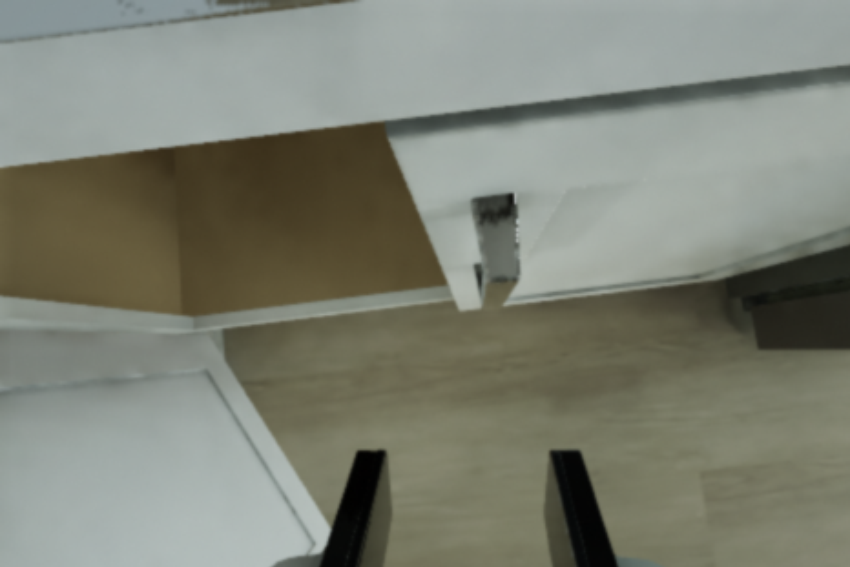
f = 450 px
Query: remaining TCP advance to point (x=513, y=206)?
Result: 75 mm
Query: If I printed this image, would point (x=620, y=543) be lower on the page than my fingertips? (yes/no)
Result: yes
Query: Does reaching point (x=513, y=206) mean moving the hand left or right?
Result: right
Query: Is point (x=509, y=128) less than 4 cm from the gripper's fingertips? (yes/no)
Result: no
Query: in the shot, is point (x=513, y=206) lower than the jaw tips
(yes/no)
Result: no
